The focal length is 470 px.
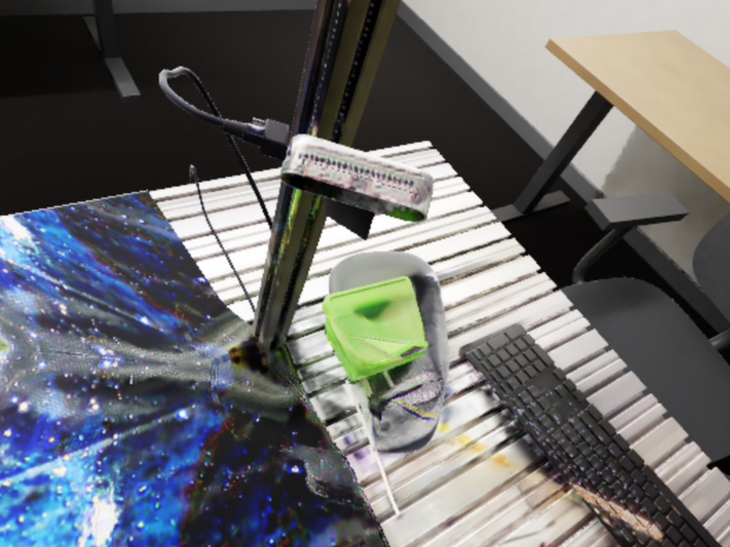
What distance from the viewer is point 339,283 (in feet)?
2.185

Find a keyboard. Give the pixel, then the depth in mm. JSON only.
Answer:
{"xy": [566, 433], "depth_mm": 608}

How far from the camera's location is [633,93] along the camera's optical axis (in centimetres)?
143.7

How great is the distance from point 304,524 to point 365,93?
0.410 meters

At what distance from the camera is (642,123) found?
136.9 centimetres

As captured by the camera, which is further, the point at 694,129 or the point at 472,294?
the point at 694,129

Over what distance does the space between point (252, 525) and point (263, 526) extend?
0.037ft

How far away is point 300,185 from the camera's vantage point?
28.4 cm

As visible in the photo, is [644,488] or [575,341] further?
[575,341]

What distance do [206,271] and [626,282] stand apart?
1135 millimetres

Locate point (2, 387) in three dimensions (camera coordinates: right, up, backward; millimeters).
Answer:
(-383, -120, -463)

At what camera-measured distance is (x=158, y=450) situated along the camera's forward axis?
0.469 meters

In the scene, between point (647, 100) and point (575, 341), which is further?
point (647, 100)

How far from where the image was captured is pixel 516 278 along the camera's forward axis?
2.614ft

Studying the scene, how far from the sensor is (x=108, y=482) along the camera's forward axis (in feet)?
1.432

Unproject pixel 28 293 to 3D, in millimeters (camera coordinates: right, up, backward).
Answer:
(-402, -25, -537)

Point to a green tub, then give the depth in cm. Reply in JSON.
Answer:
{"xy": [380, 310], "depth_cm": 57.6}

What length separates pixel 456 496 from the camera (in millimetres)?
533

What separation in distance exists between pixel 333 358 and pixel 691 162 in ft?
3.841
